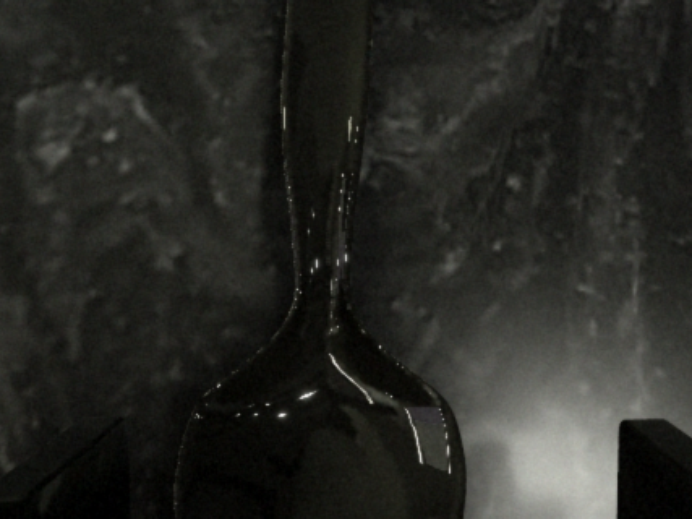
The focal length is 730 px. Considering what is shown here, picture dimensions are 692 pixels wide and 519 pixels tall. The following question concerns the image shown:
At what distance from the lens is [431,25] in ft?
0.644

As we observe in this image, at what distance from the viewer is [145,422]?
0.164 metres

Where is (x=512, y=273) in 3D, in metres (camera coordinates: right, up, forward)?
(0.040, -0.003, 0.175)

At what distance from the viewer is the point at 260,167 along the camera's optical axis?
0.602 feet

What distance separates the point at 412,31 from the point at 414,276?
68mm

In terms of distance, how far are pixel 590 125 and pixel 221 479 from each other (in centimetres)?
12.5

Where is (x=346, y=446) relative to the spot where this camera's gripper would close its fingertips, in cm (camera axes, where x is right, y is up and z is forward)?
(-0.5, -0.5, 3.1)

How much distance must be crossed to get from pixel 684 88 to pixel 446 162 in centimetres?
6.7

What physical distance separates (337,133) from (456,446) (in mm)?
71

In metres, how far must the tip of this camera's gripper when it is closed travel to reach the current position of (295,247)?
0.049

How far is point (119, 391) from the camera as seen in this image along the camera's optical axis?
0.166 meters

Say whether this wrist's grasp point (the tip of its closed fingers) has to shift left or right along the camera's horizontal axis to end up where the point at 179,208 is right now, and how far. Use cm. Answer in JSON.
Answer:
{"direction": "left", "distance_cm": 4.6}

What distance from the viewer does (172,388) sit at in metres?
0.167

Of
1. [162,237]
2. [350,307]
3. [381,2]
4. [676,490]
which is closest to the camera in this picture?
[676,490]

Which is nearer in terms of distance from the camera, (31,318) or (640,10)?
(31,318)

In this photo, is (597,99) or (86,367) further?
(597,99)

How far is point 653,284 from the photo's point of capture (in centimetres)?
17.4

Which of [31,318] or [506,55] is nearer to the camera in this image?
[31,318]

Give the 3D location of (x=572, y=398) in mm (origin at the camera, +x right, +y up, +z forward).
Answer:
(52, -32, 166)

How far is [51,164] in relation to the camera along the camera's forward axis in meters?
0.184

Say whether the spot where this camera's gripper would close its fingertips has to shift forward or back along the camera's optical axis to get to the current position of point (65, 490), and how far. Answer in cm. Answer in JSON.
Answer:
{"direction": "back", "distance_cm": 3.5}

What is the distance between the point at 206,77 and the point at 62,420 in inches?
3.62

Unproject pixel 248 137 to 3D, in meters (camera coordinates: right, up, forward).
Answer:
(-0.025, 0.031, 0.186)

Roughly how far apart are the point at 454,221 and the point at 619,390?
5.5 cm

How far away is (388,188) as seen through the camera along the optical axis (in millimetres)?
182

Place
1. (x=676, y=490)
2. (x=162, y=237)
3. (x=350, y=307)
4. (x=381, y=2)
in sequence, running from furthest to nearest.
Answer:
(x=381, y=2) → (x=162, y=237) → (x=350, y=307) → (x=676, y=490)

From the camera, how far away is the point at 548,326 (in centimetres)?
17.1
